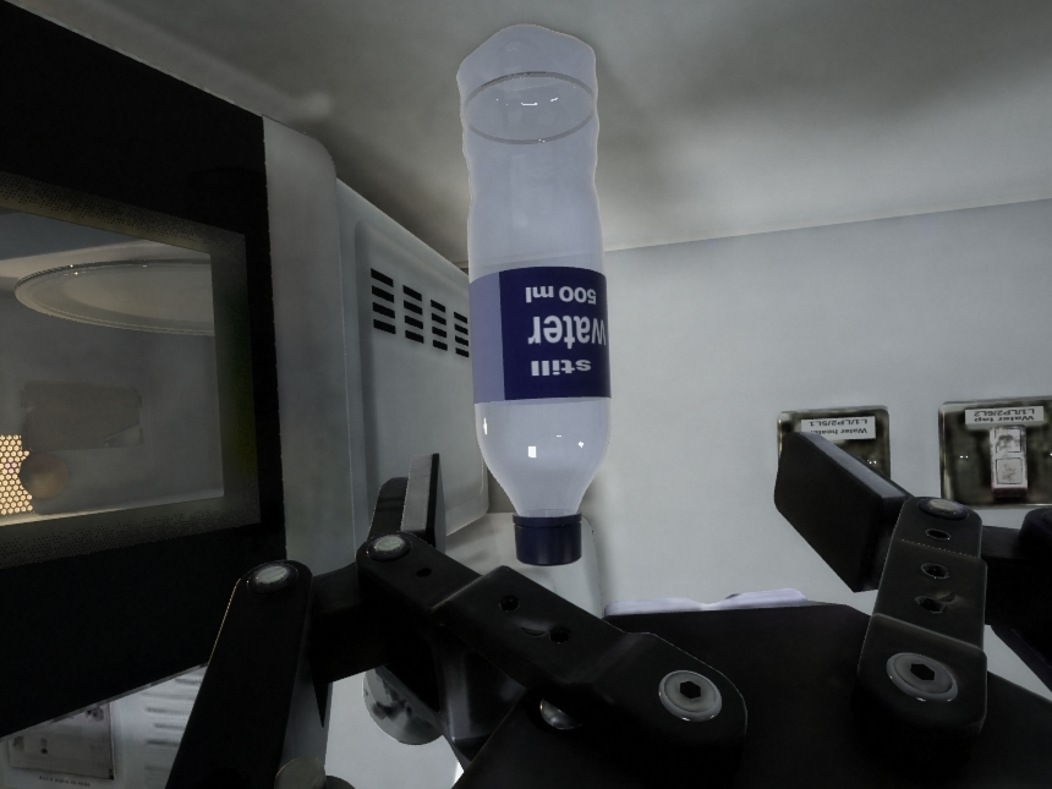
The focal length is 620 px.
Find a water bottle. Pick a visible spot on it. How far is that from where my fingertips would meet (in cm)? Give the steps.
Where the fingertips would meet: at (601, 457), depth ≈ 16.6 cm
Water bottle: at (520, 237), depth ≈ 24.7 cm
Ahead = object depth − fingertip depth = 24.7 − 16.6 = 8.1 cm
Right of the fingertips ≈ -2.0 cm
Down from the fingertips ≈ -8.5 cm
Total distance = √(ahead² + right² + down²) = √(8.1² + (-2.0)² + (-8.5)²) = 11.9 cm
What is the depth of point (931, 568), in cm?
8.8
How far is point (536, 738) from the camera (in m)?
0.072
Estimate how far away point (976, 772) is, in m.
0.065
